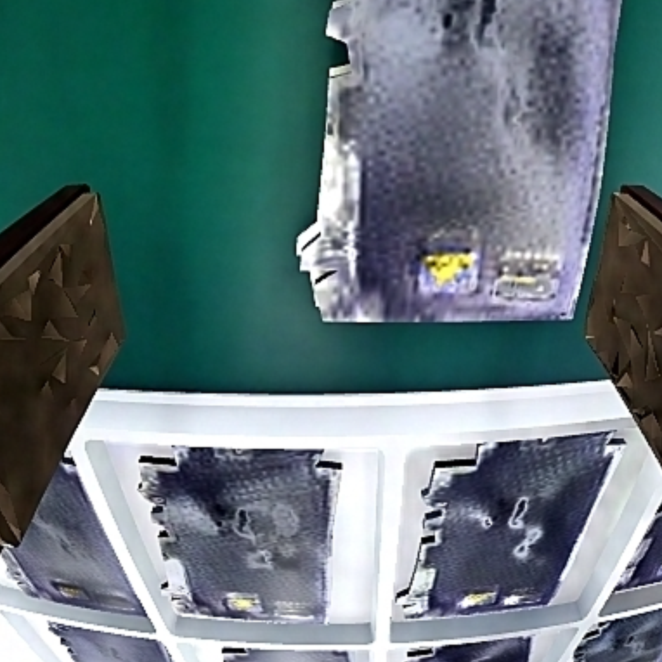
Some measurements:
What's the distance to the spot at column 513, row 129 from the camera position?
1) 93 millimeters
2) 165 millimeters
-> 1) 93 millimeters
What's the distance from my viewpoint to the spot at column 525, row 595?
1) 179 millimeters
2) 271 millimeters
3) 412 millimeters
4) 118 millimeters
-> 1) 179 millimeters
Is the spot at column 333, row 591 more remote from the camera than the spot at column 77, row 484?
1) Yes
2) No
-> 1) Yes
